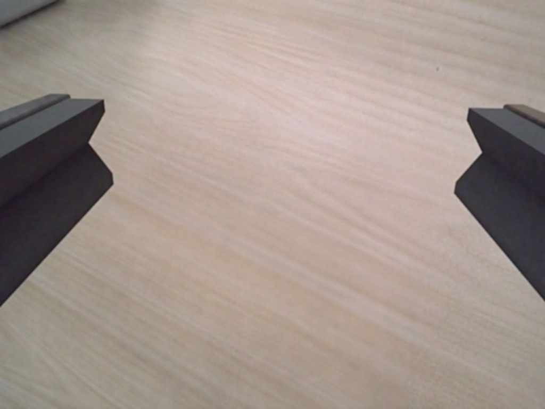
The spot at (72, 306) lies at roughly 32.6 centimeters from the camera.
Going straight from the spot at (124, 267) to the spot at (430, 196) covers 19.5 centimeters.
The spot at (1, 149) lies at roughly 6.9 centimeters from the camera.
